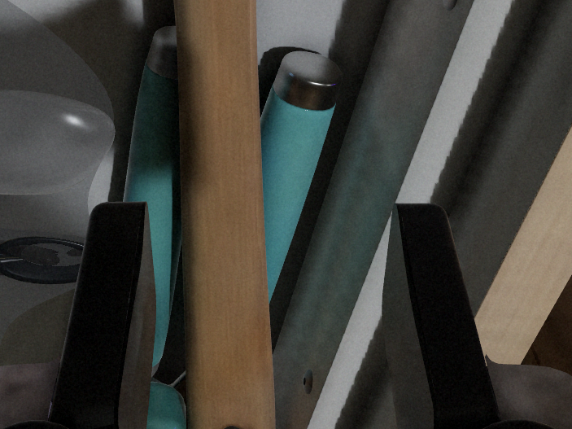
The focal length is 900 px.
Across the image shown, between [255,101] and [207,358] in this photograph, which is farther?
[207,358]

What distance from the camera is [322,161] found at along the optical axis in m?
0.287

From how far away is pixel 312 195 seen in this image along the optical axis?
295 millimetres

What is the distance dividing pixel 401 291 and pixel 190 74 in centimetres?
12.7

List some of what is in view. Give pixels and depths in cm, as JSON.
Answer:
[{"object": "wooden spoon", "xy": [222, 308], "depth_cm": 26.7}]

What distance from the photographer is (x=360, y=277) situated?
0.828 ft

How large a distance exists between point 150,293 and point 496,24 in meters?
0.117

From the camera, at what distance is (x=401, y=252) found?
4.46 inches

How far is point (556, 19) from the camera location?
7.71 inches

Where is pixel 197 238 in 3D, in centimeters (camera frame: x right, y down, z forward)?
(-2.5, 0.7, 25.4)

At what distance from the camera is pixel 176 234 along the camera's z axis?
272 mm

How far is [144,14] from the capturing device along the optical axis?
0.248 metres

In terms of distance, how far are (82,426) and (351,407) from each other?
200 mm

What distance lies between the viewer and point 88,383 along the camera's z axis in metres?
0.094

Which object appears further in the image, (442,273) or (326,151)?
(326,151)

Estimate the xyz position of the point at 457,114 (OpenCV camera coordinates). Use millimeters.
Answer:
(41, -24, 218)

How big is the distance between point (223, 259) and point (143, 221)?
0.469ft

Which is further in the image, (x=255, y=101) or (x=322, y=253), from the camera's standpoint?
(x=322, y=253)
